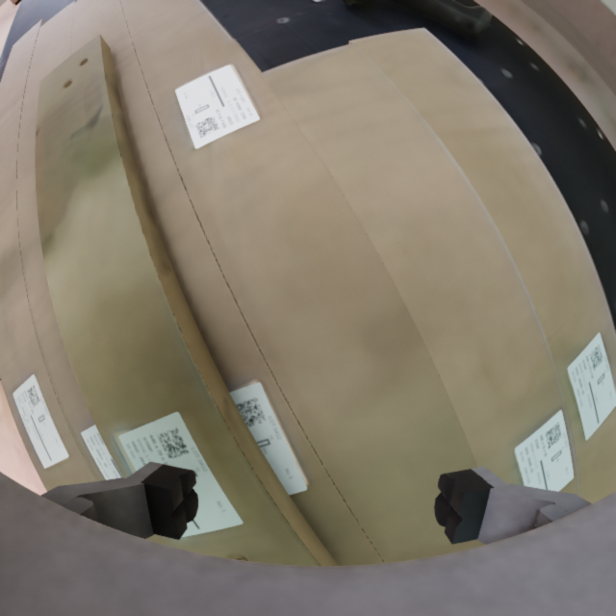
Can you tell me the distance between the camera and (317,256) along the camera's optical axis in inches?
5.56

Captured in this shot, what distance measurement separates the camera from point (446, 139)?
14.3 cm

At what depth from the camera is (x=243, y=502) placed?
0.11 meters

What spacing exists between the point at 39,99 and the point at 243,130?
204 mm

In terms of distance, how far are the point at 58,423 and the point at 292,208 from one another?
20.0 centimetres

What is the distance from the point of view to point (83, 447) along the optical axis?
0.14m

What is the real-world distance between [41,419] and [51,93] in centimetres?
25.2

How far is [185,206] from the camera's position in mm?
146

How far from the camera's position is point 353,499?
0.13 meters

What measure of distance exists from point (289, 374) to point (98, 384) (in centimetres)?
9.5

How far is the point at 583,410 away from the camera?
129 mm

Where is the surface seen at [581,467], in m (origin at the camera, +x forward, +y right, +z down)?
(0.126, 0.186, 0.108)

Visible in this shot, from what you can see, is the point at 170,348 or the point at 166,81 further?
the point at 166,81

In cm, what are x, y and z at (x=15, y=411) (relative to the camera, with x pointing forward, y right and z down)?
(14.4, -22.1, 7.8)

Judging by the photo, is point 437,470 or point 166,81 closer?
point 437,470

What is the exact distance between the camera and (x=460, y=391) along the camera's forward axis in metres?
0.13
